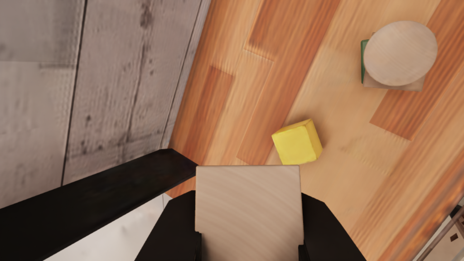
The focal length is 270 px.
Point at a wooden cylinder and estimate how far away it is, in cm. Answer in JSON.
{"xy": [414, 48], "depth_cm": 11.5}
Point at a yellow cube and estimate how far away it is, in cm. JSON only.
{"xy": [306, 142], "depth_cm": 20.3}
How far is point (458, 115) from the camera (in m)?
0.184
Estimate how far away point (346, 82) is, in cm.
21.0
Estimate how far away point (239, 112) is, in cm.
25.5
